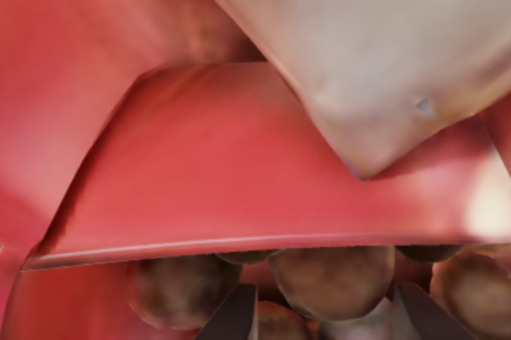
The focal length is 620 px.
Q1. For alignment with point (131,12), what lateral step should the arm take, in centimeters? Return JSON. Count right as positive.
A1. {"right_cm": -3.5}

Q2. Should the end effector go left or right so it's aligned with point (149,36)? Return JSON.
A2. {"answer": "left"}

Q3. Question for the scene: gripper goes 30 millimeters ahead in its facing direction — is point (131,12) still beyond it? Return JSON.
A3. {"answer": false}

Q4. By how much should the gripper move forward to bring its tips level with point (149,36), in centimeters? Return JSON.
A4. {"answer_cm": 1.3}

